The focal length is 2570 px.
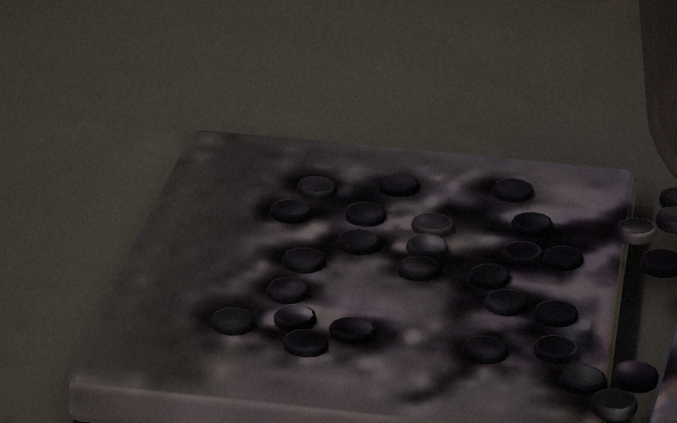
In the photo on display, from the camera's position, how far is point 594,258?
0.57m

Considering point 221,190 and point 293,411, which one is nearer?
point 293,411

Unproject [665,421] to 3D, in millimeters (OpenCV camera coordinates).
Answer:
(63, 40, 492)

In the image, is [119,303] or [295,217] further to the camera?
[295,217]

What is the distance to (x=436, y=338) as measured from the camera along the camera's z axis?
0.54m

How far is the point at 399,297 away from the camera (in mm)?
556

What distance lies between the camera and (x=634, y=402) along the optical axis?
516mm

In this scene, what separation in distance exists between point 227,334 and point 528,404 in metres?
0.07

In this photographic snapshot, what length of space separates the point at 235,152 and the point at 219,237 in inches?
1.74

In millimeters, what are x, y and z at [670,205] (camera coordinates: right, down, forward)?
(77, -1, 597)

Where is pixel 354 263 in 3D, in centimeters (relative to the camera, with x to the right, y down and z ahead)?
(0.4, 1.2, 56.9)

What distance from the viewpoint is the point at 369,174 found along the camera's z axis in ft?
2.00

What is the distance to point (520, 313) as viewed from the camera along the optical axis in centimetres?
55.1

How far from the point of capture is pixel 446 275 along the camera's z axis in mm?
566

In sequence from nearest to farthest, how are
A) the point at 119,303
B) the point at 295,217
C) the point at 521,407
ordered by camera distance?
the point at 521,407 → the point at 119,303 → the point at 295,217

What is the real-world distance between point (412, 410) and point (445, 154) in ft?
0.39

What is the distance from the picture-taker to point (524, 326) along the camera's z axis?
0.55 metres

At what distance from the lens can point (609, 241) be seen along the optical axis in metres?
0.58

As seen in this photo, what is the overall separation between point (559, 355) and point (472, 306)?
0.03 m

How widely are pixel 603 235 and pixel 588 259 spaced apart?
0.041 feet

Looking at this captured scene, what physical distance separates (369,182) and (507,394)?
99 mm

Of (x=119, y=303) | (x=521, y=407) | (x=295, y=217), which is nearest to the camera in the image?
(x=521, y=407)
